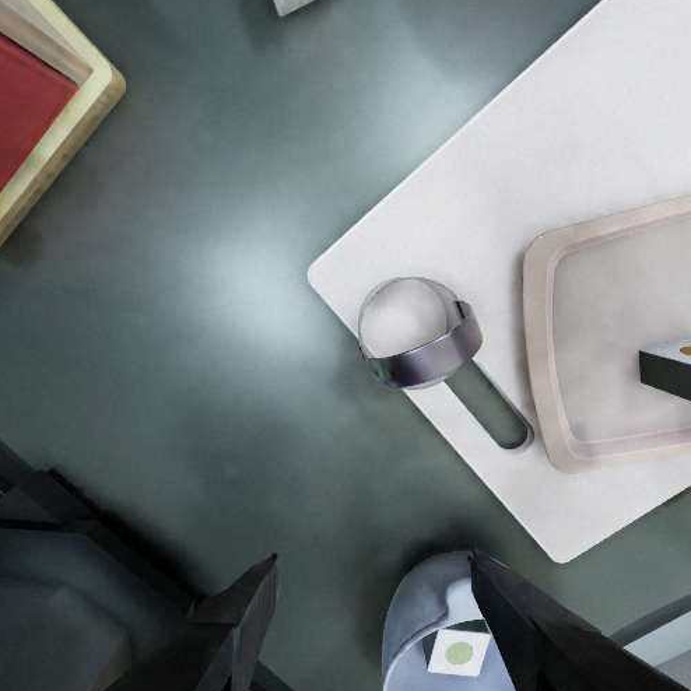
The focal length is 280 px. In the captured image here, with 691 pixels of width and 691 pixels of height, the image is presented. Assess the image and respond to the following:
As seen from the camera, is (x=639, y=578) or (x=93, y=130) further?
(x=639, y=578)

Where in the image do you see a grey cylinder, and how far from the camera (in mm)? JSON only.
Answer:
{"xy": [462, 316], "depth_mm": 132}

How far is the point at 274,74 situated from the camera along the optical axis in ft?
0.45

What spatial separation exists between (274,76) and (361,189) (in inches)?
2.89

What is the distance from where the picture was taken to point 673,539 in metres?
0.20

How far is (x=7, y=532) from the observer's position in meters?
0.19

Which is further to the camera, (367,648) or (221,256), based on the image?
(367,648)

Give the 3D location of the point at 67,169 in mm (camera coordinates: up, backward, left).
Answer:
(103, -157, 158)

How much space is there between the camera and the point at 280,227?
15.9cm

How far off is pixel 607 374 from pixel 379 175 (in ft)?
0.59

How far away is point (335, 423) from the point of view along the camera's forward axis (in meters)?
0.19

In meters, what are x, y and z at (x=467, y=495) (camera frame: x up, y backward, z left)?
(-0.104, -0.203, -0.088)

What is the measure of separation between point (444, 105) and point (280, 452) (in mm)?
234

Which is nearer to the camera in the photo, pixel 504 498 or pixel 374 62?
pixel 374 62

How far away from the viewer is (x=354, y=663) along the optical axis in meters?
0.25

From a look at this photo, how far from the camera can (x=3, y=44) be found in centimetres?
10.8

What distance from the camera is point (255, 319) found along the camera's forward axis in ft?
0.57

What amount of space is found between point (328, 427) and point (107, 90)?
0.22 m
